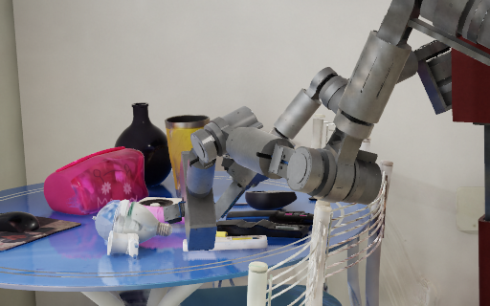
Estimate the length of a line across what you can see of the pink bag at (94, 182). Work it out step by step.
Actual size ≈ 21.2 cm
Endpoints: (45, 196), (144, 169)
Size in the image = √((144 − 45)² + (196 − 169)²) = 103 px
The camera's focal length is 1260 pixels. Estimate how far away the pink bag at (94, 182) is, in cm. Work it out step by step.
Depth = focal length × actual size / size in the image = 1260 × 21.2 / 103 = 259.3 cm
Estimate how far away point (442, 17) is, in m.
1.60
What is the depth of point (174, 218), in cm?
209.3
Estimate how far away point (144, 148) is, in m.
2.66
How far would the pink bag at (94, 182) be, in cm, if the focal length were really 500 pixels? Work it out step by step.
Depth = focal length × actual size / size in the image = 500 × 21.2 / 103 = 102.9 cm
